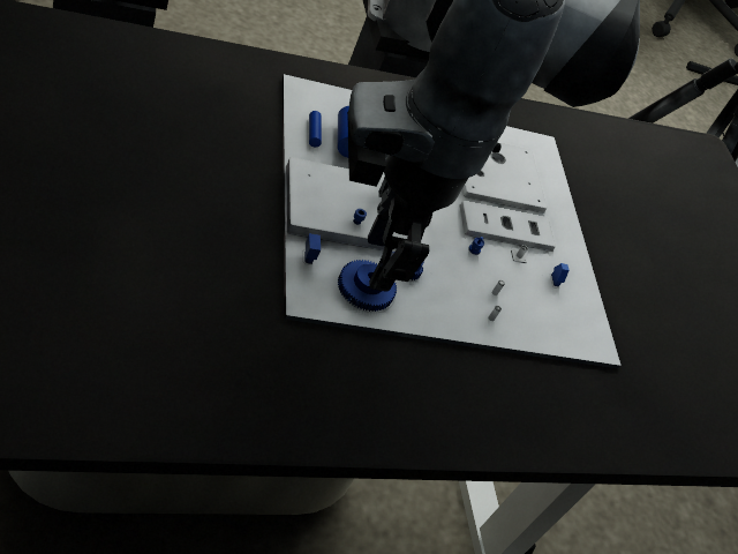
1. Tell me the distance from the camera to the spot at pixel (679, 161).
I'd say 1358mm.
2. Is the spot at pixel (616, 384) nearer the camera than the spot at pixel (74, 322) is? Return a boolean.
false
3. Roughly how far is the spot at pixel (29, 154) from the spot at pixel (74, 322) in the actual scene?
They're about 215mm apart.
